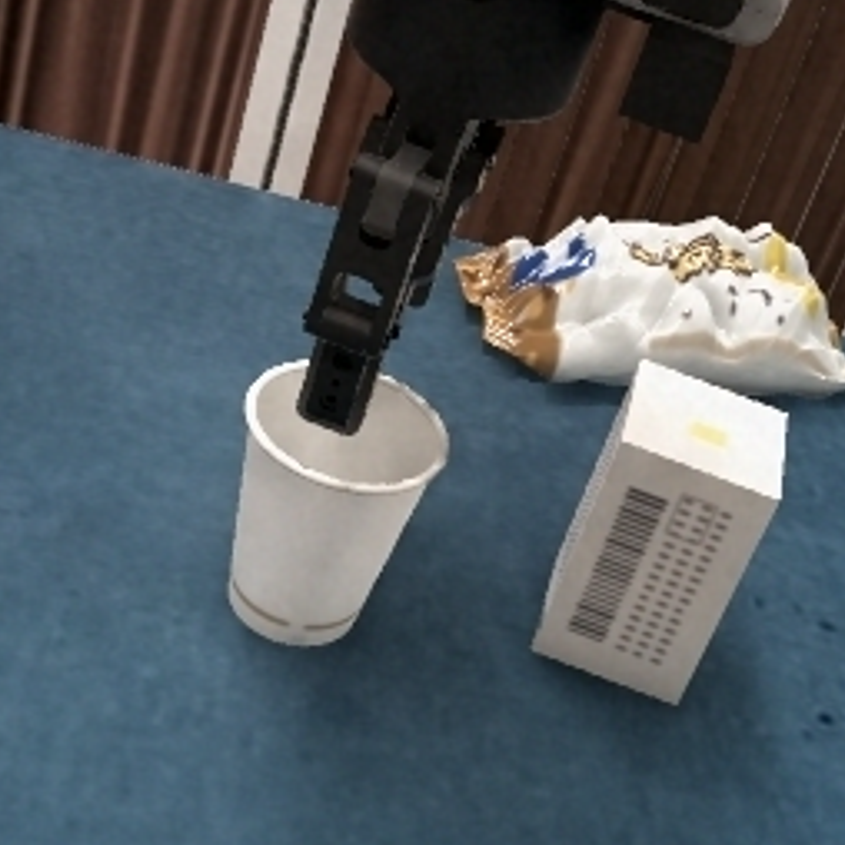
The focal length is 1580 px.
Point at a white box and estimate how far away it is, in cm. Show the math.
Location: (637, 613)
Opposite edges: (605, 678), (727, 389)
Size in pixels = sqrt((727 - 605)**2 + (678 - 389)**2) = 314 px
Actual size ~ 12.5 cm
Depth = focal length * actual size / size in pixels = 1580 * 12.5 / 314 = 62.9 cm
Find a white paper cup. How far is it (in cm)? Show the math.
Location: (311, 560)
Opposite edges: (239, 496), (411, 513)
Size in pixels = sqrt((411 - 239)**2 + (513 - 496)**2) = 173 px
Actual size ~ 6.3 cm
Depth = focal length * actual size / size in pixels = 1580 * 6.3 / 173 = 57.5 cm
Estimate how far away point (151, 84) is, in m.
1.070
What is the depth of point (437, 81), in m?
0.465
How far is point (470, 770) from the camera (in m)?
0.569
